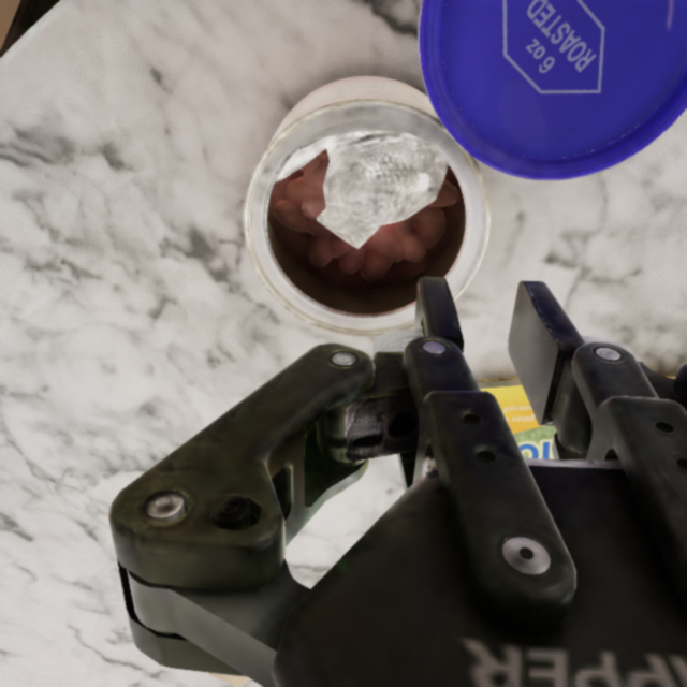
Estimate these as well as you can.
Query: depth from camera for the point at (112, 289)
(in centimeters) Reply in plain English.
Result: It's roughly 29.6 centimeters from the lens.
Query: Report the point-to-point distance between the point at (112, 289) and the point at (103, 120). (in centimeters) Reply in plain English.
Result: Around 7.7 centimeters, point to point.
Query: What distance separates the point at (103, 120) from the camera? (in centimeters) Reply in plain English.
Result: 25.7 centimeters, roughly.
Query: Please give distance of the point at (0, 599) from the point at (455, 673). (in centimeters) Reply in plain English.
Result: It's about 44.0 centimeters.
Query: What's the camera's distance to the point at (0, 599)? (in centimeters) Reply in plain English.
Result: 41.1 centimeters from the camera.
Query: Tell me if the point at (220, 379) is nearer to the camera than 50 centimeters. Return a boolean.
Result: True
